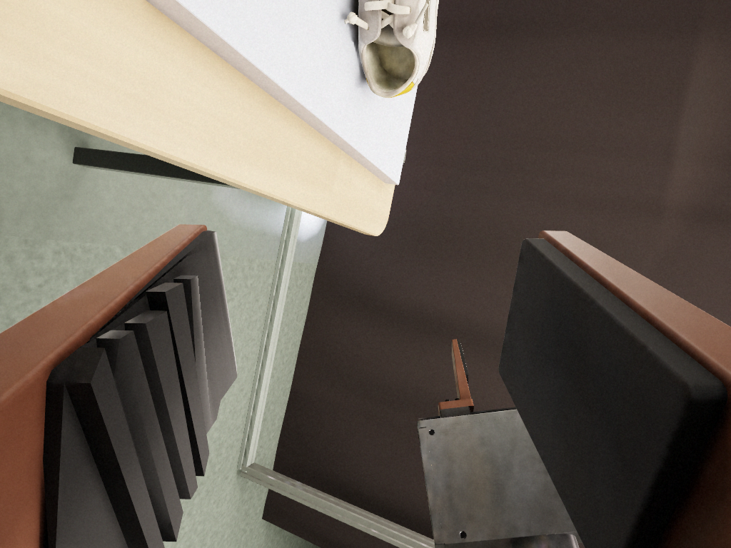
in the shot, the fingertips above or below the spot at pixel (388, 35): below
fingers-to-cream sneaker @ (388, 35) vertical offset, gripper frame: up 7.6 cm
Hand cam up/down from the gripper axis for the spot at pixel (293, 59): up
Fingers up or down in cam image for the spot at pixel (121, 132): up
